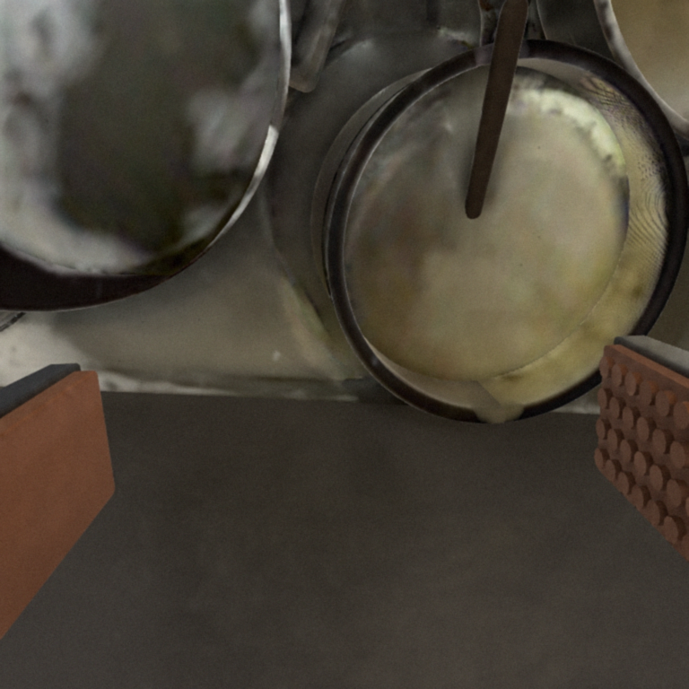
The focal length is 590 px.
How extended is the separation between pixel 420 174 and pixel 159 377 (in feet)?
0.800

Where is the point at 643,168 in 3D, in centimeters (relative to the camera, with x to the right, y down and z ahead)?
(18.5, -10.9, 36.3)

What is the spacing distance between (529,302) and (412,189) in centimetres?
11.6

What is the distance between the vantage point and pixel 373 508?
34.5 cm

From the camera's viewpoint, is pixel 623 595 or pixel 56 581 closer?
pixel 56 581

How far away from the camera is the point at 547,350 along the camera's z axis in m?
0.418

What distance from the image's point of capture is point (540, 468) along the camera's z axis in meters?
0.417

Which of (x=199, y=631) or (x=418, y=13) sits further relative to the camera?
(x=418, y=13)

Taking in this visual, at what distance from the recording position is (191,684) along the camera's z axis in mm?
225

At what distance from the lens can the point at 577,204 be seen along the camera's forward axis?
0.383m

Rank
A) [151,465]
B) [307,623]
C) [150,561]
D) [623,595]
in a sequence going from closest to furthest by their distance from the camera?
[307,623] < [150,561] < [623,595] < [151,465]

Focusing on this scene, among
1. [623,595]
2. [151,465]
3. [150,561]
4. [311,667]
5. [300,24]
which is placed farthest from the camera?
[300,24]

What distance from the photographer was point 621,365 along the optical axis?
8.1 centimetres

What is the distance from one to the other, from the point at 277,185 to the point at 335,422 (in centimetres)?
17.6

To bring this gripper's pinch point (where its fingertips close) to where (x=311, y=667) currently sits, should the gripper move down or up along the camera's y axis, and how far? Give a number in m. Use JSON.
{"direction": "down", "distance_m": 0.123}

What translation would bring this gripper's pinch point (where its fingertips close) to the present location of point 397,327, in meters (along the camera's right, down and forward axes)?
(0.035, -0.020, 0.288)

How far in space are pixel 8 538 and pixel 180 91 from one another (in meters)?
0.283

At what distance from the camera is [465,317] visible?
396mm

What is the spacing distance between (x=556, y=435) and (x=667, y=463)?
16.65 inches

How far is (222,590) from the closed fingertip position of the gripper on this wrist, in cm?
20.6

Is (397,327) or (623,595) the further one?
(397,327)

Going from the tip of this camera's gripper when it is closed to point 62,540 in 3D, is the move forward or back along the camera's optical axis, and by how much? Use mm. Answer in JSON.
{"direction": "back", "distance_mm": 27}

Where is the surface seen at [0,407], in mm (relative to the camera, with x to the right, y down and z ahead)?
(-40, 7, 69)

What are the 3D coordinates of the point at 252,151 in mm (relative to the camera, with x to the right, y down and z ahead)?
(-48, -101, 306)

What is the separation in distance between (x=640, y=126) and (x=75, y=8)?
1.018 feet

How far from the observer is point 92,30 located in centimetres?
29.4

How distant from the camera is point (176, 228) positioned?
1.121ft
